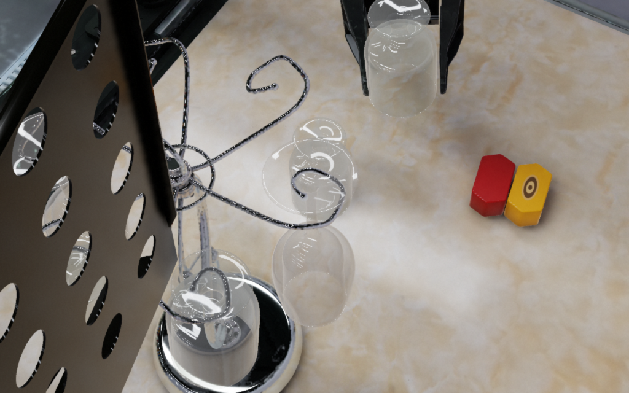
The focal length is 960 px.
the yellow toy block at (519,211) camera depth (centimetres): 103
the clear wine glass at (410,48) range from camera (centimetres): 88
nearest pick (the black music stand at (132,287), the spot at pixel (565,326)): black music stand at (132,287)
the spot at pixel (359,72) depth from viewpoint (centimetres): 117
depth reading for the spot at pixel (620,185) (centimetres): 107
